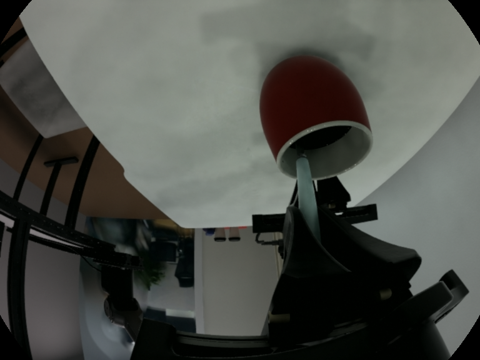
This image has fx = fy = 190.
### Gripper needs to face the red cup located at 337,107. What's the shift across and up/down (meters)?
Jog 0.018 m to the right and 0.069 m up.

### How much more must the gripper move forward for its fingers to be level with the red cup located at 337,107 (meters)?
About 0.011 m along the axis.

